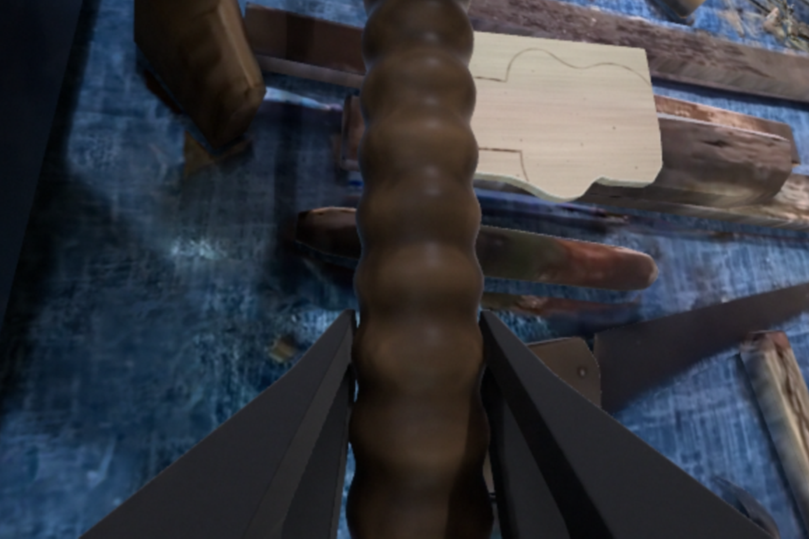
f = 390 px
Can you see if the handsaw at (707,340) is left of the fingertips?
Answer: no
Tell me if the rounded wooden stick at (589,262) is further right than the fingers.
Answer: yes
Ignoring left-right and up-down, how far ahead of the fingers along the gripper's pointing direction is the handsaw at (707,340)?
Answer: approximately 19.1 centimetres
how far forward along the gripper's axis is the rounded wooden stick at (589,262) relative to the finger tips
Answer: approximately 18.7 centimetres
